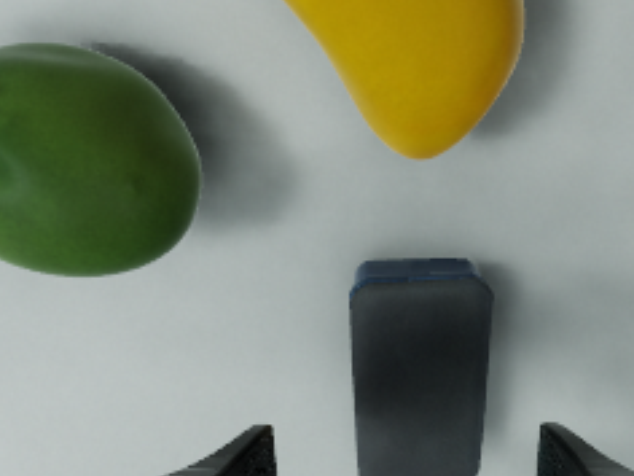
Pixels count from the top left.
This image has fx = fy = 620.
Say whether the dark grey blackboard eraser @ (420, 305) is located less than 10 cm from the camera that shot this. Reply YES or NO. NO
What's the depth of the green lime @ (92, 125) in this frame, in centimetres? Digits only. 18.5
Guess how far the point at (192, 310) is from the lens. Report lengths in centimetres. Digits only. 27.6
